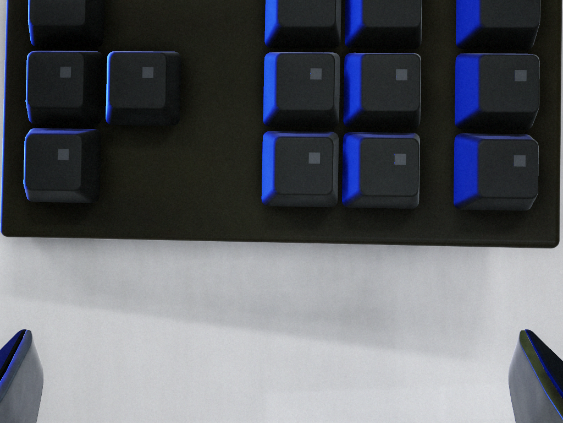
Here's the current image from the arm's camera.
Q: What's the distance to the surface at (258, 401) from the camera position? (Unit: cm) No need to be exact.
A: 18 centimetres
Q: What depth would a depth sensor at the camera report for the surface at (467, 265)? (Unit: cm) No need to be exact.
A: 19 centimetres
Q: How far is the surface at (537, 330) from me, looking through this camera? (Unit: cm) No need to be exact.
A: 19 centimetres
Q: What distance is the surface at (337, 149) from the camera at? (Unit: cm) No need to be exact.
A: 16 centimetres
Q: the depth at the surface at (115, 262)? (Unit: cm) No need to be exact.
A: 18 centimetres
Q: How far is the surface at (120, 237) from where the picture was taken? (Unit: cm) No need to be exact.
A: 16 centimetres
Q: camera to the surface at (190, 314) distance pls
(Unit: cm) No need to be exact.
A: 18 centimetres
